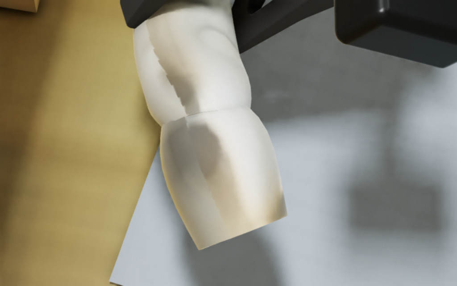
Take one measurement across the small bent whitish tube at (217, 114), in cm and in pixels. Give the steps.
Physical size ≈ 3.1 cm
Edge pixels: (161, 131), (250, 105)
Size in pixels = √((250 - 161)² + (131 - 105)²) = 93 px
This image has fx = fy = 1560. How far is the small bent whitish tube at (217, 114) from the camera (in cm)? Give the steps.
Distance from the camera = focal length × physical size / size in pixels = 1560 × 3.1 / 93 = 52.0 cm
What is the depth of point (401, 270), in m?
0.63
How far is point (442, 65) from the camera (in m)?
0.46
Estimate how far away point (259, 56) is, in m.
0.67
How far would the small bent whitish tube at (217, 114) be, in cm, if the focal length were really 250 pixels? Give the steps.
Distance from the camera = focal length × physical size / size in pixels = 250 × 3.1 / 93 = 8.3 cm
